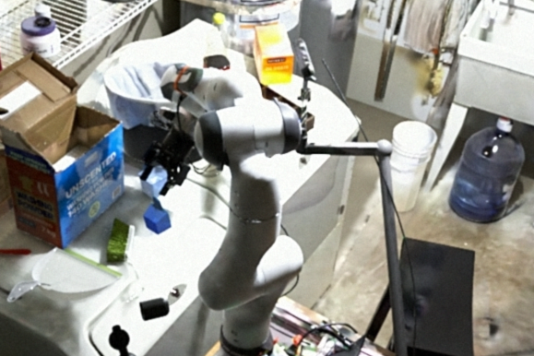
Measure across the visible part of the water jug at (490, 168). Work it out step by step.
Real span ≈ 25.8 cm
Edge pixels: (460, 159), (517, 177)
Span in pixels = √((517 − 460)² + (177 − 159)²) = 60 px
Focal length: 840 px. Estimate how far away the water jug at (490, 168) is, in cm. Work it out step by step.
Distance = focal length × real span ÷ span in pixels = 840 × 25.8 ÷ 60 = 361.2 cm
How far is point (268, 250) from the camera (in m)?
1.766
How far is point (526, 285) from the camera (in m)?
3.535
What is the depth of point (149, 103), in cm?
230.2
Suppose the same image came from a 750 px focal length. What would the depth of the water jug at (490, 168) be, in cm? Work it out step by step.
Distance = focal length × real span ÷ span in pixels = 750 × 25.8 ÷ 60 = 322.5 cm
